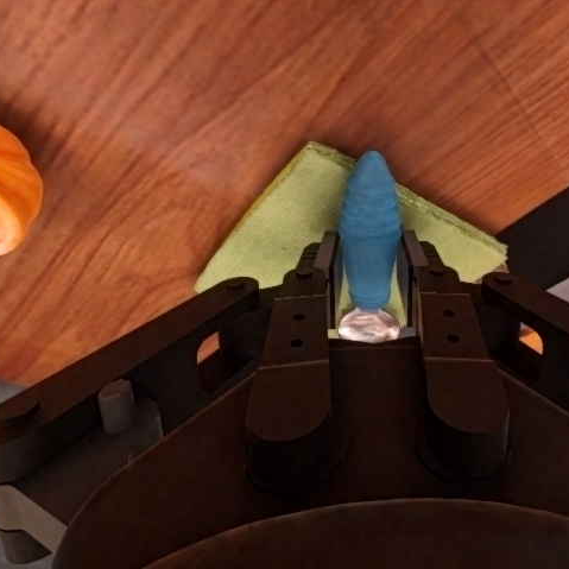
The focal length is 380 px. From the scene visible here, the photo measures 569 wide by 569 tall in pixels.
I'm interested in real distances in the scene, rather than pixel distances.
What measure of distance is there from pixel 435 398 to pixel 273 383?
0.083 ft

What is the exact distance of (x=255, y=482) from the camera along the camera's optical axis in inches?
2.51

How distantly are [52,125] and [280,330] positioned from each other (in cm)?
11.9

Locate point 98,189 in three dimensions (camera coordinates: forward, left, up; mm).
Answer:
(169, 67, 43)

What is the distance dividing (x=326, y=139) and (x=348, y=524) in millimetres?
127

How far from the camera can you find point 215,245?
188 mm

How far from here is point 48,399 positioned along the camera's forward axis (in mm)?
87

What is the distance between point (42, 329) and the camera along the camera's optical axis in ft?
0.834

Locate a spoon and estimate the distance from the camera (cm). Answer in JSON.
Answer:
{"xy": [373, 226], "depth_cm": 13.3}

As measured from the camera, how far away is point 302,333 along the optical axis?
0.274 ft

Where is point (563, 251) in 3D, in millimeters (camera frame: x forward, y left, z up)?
(221, -189, 22)

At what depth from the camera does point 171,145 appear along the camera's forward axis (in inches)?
5.79

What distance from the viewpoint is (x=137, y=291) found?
0.221m

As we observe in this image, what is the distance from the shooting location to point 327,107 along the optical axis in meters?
0.124
